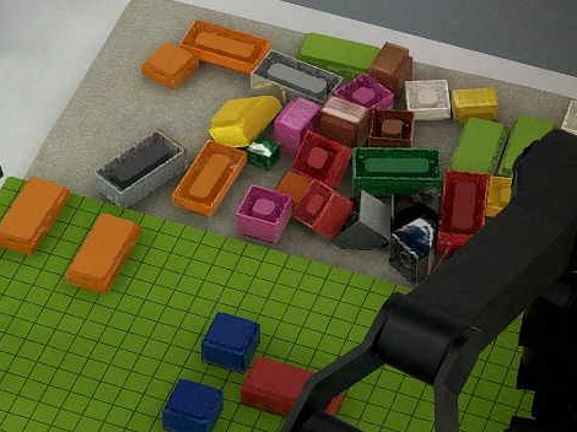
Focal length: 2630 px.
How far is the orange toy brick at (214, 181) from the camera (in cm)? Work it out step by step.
True span ≈ 3.4 cm
Edges: (190, 166), (228, 190)
Span in the image = √((228 − 190)² + (190 − 166)²) = 45 px
Depth = focal length × true span / span in the image = 2630 × 3.4 / 45 = 198.7 cm
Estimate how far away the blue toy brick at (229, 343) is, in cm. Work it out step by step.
True span ≈ 3.7 cm
Edges: (223, 367), (238, 316)
Span in the image = √((238 − 223)² + (367 − 316)²) = 53 px
Depth = focal length × true span / span in the image = 2630 × 3.7 / 53 = 183.6 cm
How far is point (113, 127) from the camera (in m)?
1.997
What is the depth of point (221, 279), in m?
1.873
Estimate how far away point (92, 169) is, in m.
1.966
